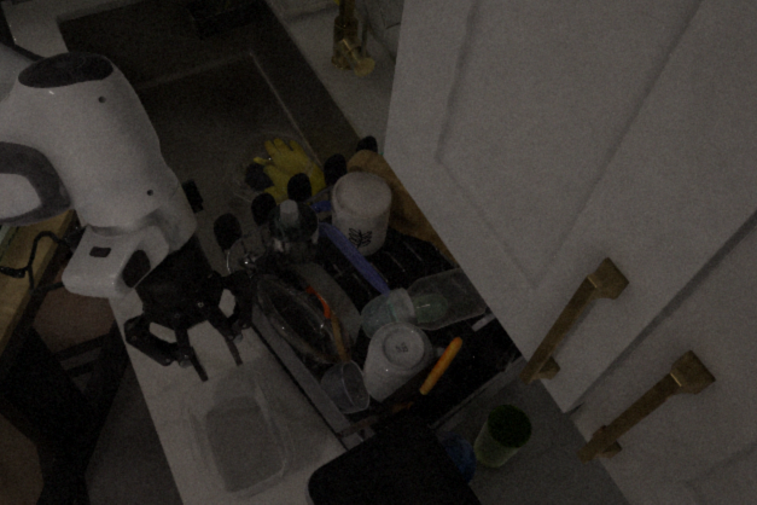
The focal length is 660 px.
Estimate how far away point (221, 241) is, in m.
0.904
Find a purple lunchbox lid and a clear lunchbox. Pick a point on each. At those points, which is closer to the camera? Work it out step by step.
Purple lunchbox lid: at (366, 268), depth ≈ 78.9 cm
Clear lunchbox: at (240, 423), depth ≈ 87.6 cm
Comparison: 78.9 < 87.6
Closer to the camera: purple lunchbox lid
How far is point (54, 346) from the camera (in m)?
1.913
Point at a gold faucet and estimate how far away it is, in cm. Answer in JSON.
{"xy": [349, 35], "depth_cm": 119.6}
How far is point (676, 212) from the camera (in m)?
0.338
